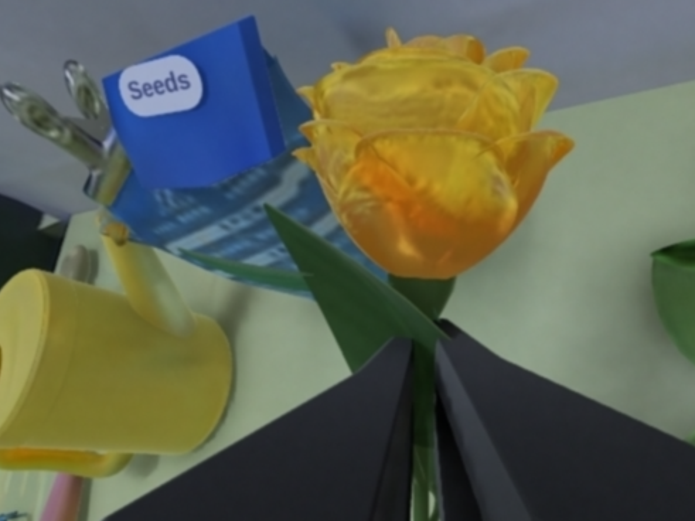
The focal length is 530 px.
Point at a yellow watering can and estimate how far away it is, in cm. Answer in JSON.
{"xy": [62, 351], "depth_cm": 26.2}
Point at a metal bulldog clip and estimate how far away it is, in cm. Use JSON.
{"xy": [111, 163], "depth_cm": 19.0}
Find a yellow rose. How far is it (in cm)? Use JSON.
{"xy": [432, 150], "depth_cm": 7.7}
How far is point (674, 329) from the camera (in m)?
0.19
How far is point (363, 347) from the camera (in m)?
0.10
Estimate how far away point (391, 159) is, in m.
0.08
